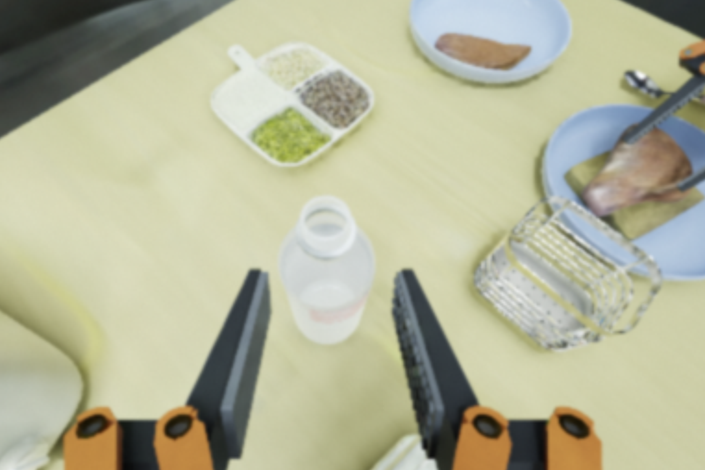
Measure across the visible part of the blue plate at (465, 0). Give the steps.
Real span ≈ 21.2 cm
Edge pixels: (410, 24), (571, 24)
Span in pixels = 571 - 410 = 161 px
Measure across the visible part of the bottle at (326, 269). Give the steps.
Real span ≈ 5.9 cm
Edge pixels: (283, 285), (373, 253)
Span in pixels = sqrt((373 - 283)^2 + (285 - 253)^2) = 96 px
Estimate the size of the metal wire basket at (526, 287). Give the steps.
Real span ≈ 12.8 cm
Edge pixels: (510, 233), (626, 332)
Span in pixels = sqrt((626 - 510)^2 + (332 - 233)^2) = 153 px
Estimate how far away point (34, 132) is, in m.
0.469
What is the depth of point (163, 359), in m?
0.354
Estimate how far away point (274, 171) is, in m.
0.445
